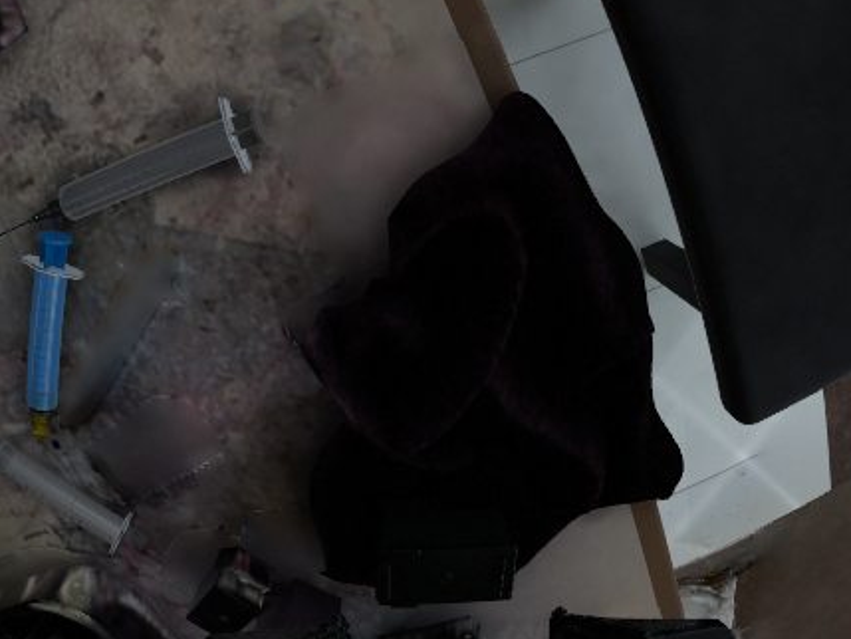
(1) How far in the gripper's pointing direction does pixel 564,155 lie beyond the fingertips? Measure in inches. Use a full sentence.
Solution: Depth-wise, along the approach, pixel 564,155 lies in front of the fingers by 1.4 in.
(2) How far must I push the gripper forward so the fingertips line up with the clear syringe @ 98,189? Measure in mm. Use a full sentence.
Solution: Projected onto the approach axis, the distance from the fingertips to the clear syringe @ 98,189 comes to 34 mm.
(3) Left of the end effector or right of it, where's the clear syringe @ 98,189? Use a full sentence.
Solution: To center on the clear syringe @ 98,189, the arm must translate left.
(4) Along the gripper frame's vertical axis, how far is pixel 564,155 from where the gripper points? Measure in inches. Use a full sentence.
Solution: In the gripper frame, the vertical correction needed to align with pixel 564,155 is 6.4 in up.
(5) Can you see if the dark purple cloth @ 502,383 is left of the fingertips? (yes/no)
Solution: no
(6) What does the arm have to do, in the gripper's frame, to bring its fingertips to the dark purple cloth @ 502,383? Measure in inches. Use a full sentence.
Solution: Measured from the fingertips in the gripper frame, the dark purple cloth @ 502,383 lies 0.9 in to the right, 3.1 in up and 2.0 in forward.
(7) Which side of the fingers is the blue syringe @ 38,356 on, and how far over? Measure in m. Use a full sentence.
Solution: Relative to the jaws, the side-to-side position of the blue syringe @ 38,356 is 0.173 m to the left.
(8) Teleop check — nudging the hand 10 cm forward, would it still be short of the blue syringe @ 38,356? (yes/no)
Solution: no
